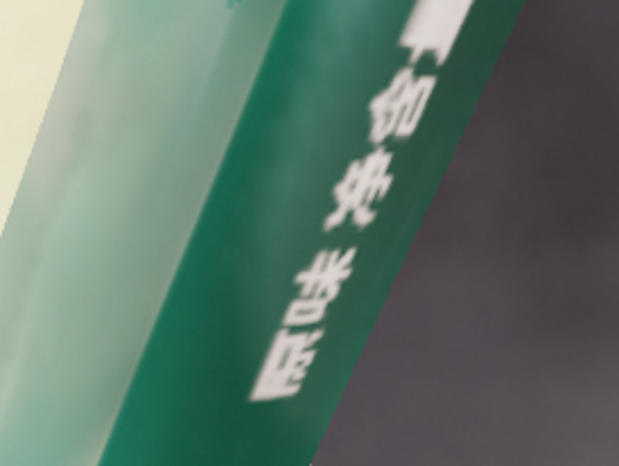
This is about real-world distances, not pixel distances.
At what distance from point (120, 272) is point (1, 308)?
1.0 centimetres

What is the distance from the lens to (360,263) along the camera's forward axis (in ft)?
0.377

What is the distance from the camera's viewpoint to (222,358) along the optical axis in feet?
0.367

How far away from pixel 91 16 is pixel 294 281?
2.5 centimetres

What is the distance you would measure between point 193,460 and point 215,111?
0.030 meters

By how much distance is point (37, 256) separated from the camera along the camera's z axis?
0.356 feet

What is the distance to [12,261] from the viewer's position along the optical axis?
0.358ft

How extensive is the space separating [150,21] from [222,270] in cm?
1.9

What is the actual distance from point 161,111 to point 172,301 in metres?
0.014

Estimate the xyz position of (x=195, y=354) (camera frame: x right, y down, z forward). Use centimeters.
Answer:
(-0.8, 0.9, 11.0)

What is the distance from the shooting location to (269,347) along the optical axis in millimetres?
114

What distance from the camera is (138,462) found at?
0.114 meters

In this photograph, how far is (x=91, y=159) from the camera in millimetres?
105

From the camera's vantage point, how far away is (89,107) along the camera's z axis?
0.103m

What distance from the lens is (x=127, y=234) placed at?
10.6 cm

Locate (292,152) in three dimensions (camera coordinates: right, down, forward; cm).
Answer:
(-0.1, -0.6, 10.4)

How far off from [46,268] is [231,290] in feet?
0.044

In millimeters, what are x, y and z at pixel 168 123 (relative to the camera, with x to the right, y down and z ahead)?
(-10, -7, 102)
